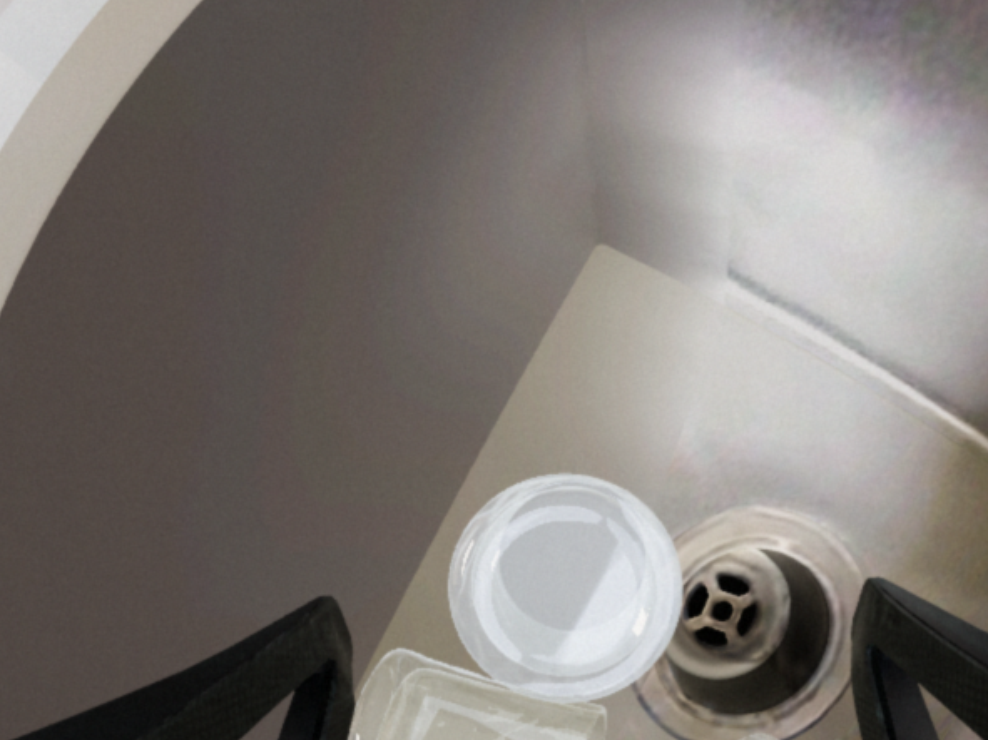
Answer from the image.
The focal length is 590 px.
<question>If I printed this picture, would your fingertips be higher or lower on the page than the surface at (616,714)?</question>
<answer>higher</answer>
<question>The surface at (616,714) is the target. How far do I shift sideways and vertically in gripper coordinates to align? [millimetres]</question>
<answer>right: 14, then down: 143</answer>
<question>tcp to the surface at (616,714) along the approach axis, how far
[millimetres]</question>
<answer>87</answer>
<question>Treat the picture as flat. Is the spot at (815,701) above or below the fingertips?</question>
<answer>below</answer>
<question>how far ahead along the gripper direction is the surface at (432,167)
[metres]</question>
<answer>0.057</answer>
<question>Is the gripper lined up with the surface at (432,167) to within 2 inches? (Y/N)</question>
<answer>N</answer>
